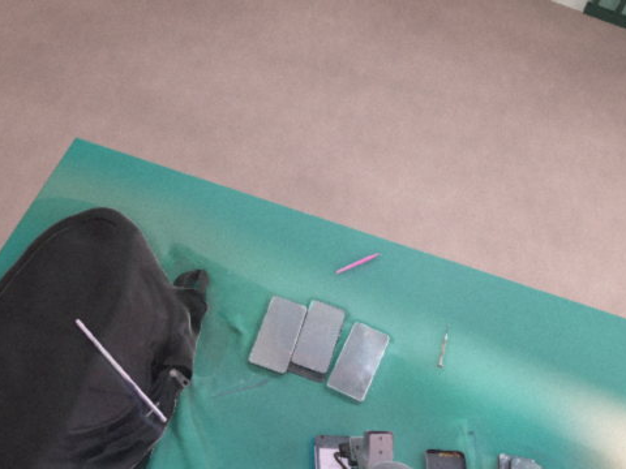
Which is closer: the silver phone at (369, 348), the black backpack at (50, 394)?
The black backpack
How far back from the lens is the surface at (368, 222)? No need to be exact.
Approximately 9 ft
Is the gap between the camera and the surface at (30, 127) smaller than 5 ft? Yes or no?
No
